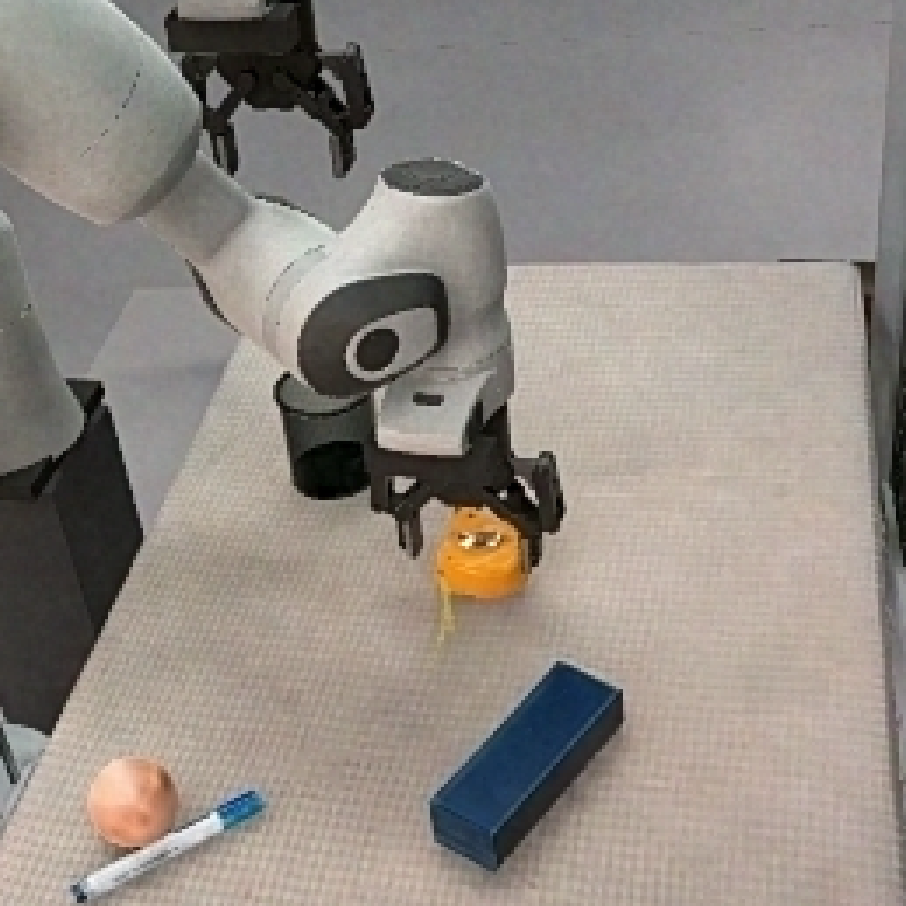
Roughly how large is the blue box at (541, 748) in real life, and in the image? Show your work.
True size ≈ 16.0 cm
Edges: (450, 849), (603, 682)
Apparent size = √((603 − 450)² + (849 − 682)²) = 226 px
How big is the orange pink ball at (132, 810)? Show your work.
True size ≈ 6.0 cm
Edges: (132, 755), (132, 845)
Apparent size = 845 − 755 = 90 px
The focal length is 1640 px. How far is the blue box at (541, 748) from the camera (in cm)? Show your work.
Distance = focal length × true size / apparent size = 1640 × 16.0 / 226 = 116.1 cm
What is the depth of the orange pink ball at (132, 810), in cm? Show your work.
Distance = focal length × true size / apparent size = 1640 × 6.0 / 90 = 109.3 cm
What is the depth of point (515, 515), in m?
1.23
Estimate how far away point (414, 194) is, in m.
1.07
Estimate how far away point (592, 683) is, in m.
1.13
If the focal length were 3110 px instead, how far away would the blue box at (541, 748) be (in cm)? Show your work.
Distance = focal length × true size / apparent size = 3110 × 16.0 / 226 = 220.2 cm
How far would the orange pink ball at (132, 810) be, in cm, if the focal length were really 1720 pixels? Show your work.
Distance = focal length × true size / apparent size = 1720 × 6.0 / 90 = 114.7 cm
